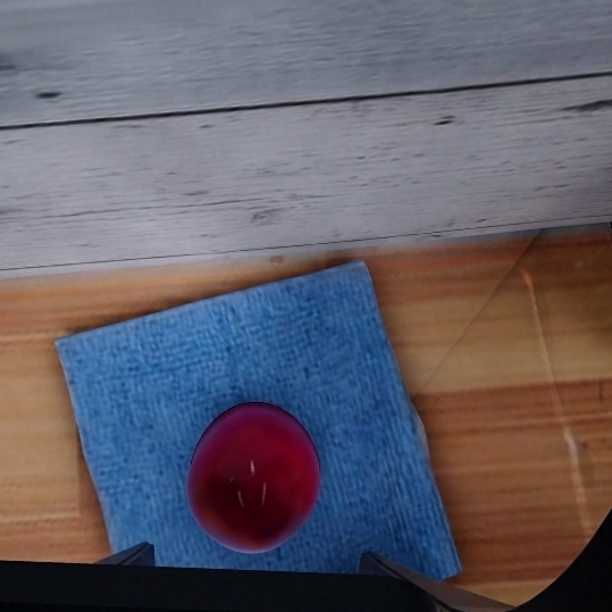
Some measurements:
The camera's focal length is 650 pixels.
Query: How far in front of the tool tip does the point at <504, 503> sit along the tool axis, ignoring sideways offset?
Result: ~5 centimetres
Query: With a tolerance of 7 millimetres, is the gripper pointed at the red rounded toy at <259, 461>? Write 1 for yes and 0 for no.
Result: 0
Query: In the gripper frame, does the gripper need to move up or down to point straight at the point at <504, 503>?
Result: down
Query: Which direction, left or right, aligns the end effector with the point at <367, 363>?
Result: right
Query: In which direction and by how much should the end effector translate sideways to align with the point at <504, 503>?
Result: right by 8 centimetres
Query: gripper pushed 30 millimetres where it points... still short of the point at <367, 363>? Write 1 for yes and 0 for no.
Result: 1
